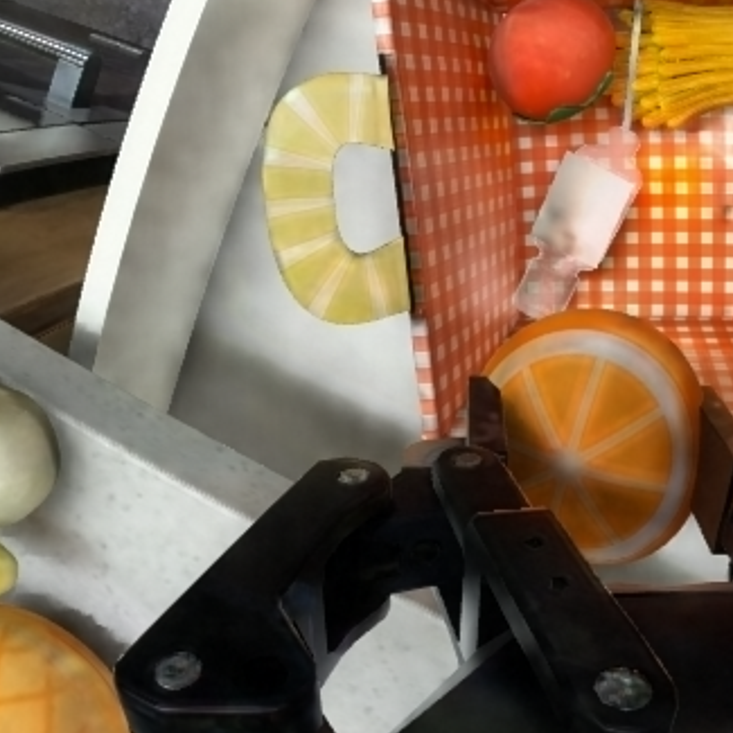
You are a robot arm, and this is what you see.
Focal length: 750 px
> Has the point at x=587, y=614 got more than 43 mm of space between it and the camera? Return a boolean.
True
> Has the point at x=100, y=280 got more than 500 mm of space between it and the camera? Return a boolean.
False
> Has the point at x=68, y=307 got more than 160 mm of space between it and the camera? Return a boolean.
True
